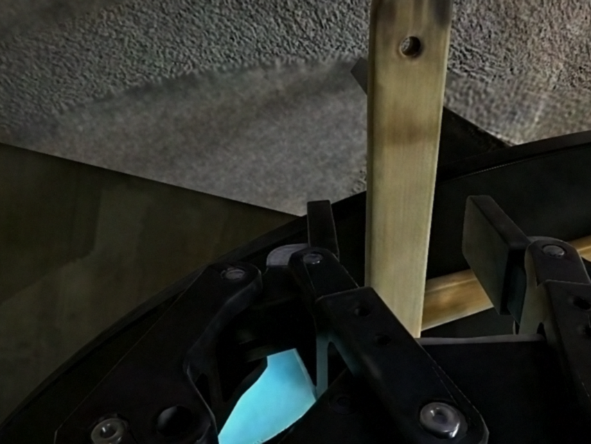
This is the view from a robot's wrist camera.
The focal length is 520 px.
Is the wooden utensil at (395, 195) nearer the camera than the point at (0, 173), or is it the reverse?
the wooden utensil at (395, 195)

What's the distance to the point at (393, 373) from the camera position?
81 millimetres

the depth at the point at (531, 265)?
119 millimetres

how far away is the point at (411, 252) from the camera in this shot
200 millimetres

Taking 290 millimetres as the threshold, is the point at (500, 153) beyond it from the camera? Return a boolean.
false

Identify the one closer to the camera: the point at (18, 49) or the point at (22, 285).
the point at (18, 49)

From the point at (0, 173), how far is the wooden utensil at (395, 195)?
1011 millimetres

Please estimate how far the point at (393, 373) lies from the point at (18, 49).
1011 millimetres

